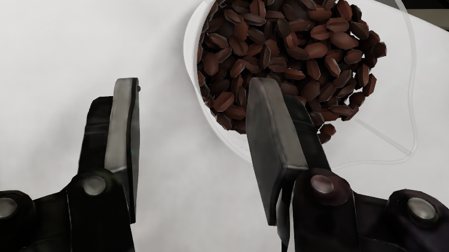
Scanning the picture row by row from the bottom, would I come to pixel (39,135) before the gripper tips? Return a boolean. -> True
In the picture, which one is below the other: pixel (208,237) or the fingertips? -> Pixel (208,237)
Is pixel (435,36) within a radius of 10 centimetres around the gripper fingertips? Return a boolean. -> False
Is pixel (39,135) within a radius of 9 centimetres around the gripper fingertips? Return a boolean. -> False
